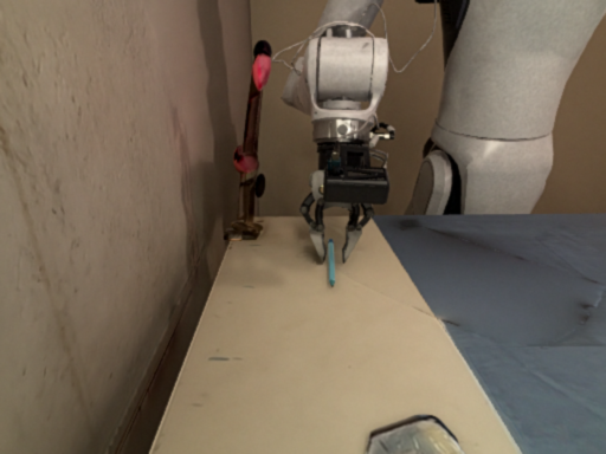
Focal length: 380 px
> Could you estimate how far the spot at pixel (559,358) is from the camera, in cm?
34.3
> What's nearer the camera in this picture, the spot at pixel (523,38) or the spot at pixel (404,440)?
spot at pixel (404,440)
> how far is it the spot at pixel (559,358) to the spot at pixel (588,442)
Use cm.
9.1
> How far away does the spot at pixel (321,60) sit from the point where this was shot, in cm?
45.4
